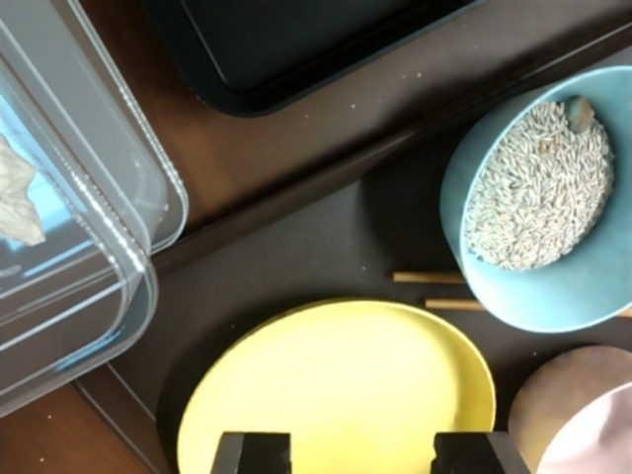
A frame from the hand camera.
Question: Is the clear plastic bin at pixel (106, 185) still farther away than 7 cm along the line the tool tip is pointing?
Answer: no

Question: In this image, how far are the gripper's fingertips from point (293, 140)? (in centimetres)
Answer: 14.5

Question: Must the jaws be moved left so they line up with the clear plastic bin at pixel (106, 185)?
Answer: yes

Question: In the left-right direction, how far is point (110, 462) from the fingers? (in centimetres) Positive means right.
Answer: -13.6

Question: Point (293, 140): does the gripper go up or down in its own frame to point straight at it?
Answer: up

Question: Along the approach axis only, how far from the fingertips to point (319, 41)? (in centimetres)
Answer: 13.1

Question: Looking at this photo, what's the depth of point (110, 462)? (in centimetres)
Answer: 25.2

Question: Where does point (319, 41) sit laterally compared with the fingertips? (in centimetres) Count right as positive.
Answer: -0.9

